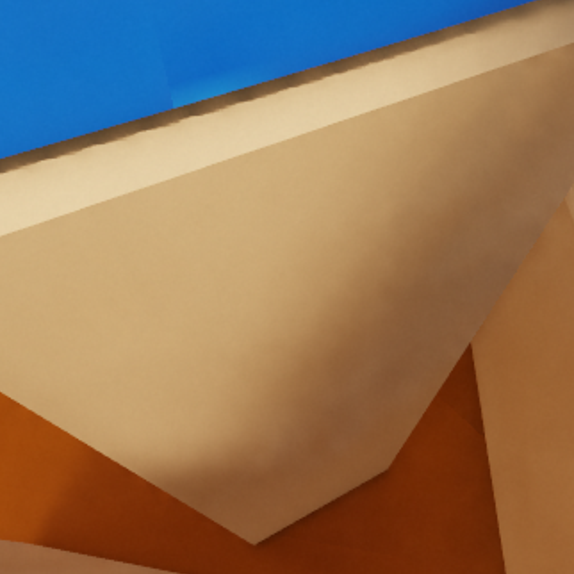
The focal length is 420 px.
Which of the spot at pixel (143,111) and the spot at pixel (500,188) is the camera farther from? Reply in plain English.
I think the spot at pixel (500,188).
Which is farther away in this picture, the spot at pixel (328,132) or the spot at pixel (387,375)? Reply in plain English.
The spot at pixel (387,375), it's more distant.
checking depth order, the spot at pixel (409,50) or the spot at pixel (557,232) nearer the camera? Reply in plain English.
The spot at pixel (409,50) is nearer the lens.
If I'm looking through this camera, how far away is the spot at pixel (286,8), in m? A rough figure will do. Reply in plain English.
Depth: 0.06 m.
Measure the spot at pixel (286,8) to the spot at pixel (387,375), straight line. [m] A rough figure will do. Reply in plain English.
Estimated: 0.17 m.
